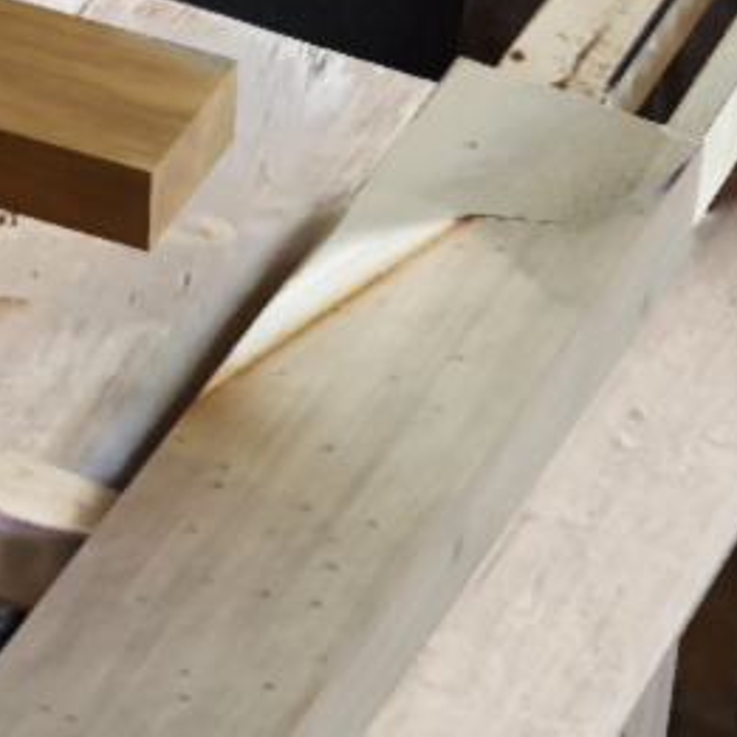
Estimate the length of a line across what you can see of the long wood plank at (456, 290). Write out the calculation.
Real size ≈ 12.6 cm
Opposite edges: (344, 204), (595, 397)
Size in the image = √((595 − 344)² + (397 − 204)²) = 317 px
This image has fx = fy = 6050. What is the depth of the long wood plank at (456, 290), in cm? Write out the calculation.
Depth = focal length × real size ÷ size in the image = 6050 × 12.6 ÷ 317 = 240.5 cm
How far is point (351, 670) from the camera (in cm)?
221.8
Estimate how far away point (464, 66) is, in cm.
250.1
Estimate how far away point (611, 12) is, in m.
2.581
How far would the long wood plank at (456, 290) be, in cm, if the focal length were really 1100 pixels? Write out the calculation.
Depth = focal length × real size ÷ size in the image = 1100 × 12.6 ÷ 317 = 43.7 cm
